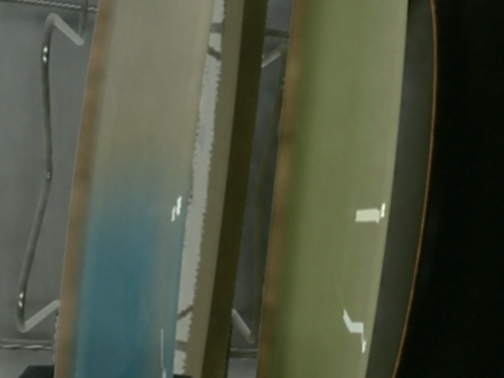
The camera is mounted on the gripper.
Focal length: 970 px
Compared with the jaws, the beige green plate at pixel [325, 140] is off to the right.
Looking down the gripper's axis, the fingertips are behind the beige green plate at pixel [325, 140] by 2.3 cm.
